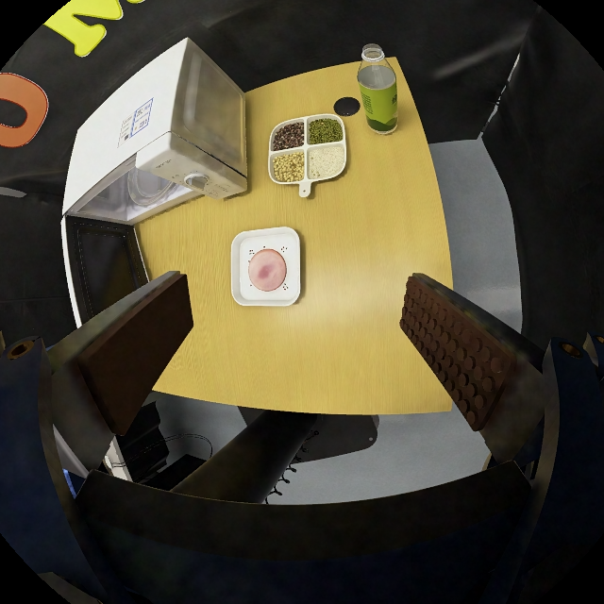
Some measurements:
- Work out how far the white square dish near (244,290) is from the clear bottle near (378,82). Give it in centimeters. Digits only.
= 46.1
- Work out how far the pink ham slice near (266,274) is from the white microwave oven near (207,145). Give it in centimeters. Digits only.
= 27.3
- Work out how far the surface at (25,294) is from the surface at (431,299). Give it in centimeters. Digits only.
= 149.5
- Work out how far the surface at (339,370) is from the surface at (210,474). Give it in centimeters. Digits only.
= 33.1
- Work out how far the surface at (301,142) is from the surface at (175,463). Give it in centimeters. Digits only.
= 198.5
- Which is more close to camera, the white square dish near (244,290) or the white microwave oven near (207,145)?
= white microwave oven
